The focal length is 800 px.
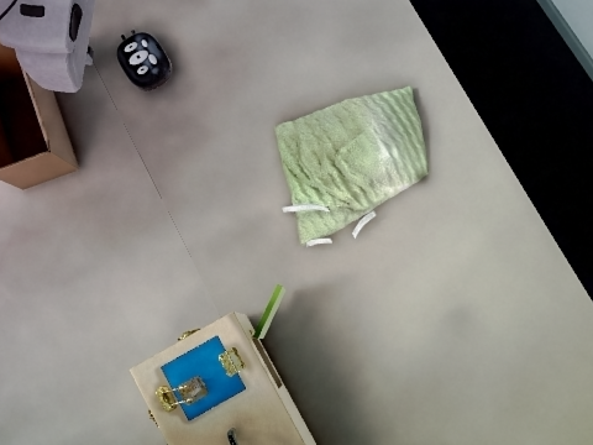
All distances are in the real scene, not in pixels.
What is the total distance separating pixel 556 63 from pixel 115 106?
81.5cm

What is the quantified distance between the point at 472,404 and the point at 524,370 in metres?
0.07

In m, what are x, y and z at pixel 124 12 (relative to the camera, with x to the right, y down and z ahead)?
(-0.214, -0.261, 1.003)

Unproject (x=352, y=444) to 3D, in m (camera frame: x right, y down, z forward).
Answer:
(0.065, 0.256, 0.919)

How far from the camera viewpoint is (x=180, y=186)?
969 millimetres

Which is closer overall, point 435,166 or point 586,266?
point 435,166

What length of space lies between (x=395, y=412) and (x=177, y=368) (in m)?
0.27

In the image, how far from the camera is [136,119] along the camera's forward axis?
983 mm

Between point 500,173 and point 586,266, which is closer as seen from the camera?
point 500,173

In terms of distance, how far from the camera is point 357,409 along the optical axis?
3.032 feet

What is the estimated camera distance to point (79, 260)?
961mm

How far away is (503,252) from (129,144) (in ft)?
1.54

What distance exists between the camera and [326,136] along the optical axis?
3.089 ft

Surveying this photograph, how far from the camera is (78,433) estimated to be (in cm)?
93.2

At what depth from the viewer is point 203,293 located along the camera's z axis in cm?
95.0

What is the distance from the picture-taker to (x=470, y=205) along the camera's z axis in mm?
953

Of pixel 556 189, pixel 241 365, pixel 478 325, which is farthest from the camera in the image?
pixel 556 189
